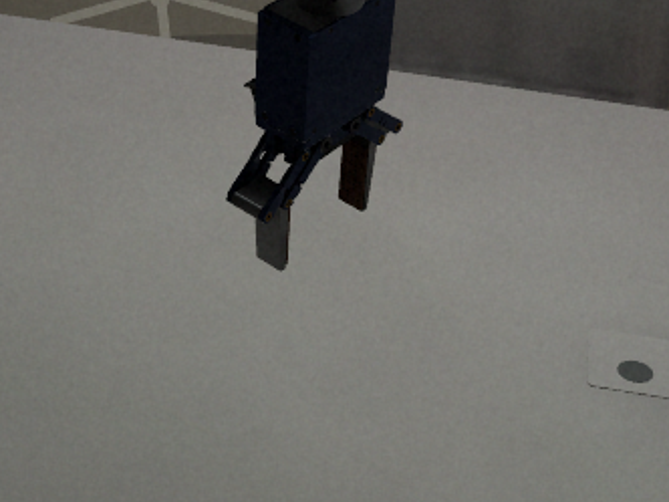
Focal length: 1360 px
Looking at the point at column 389, row 351 and the point at column 168, row 146, the one further back is the point at column 168, row 146.
Looking at the point at column 101, row 269 and the point at column 87, row 484, the one further back is the point at column 101, row 269.
Looking at the point at column 462, row 345 and the point at column 351, row 111, the one further back is the point at column 462, row 345.
